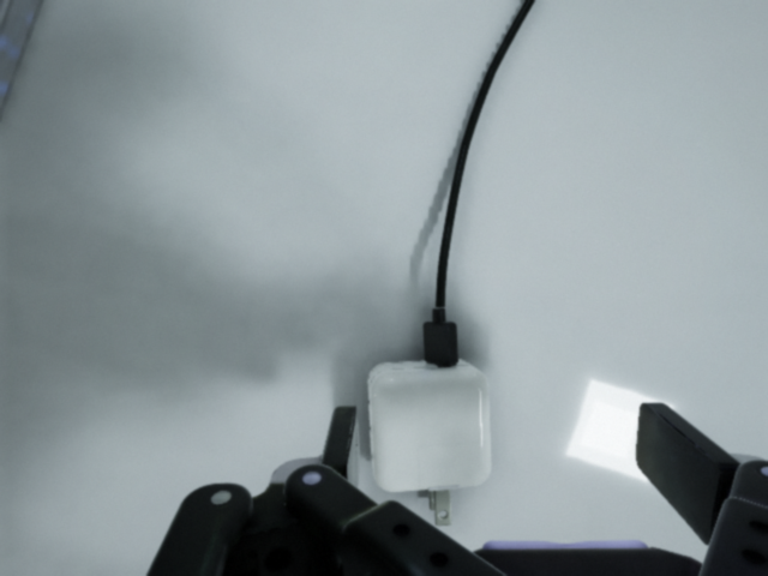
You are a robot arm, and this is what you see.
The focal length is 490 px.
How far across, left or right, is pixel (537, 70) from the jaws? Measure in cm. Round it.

right by 3cm

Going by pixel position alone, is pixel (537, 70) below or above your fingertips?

above

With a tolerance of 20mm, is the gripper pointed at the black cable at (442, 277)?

nope

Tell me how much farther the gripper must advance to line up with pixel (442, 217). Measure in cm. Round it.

6cm

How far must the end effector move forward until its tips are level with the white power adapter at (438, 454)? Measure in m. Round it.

0.01m

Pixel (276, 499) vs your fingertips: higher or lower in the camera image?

lower

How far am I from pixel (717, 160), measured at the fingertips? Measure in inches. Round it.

6in

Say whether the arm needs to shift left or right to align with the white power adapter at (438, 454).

left

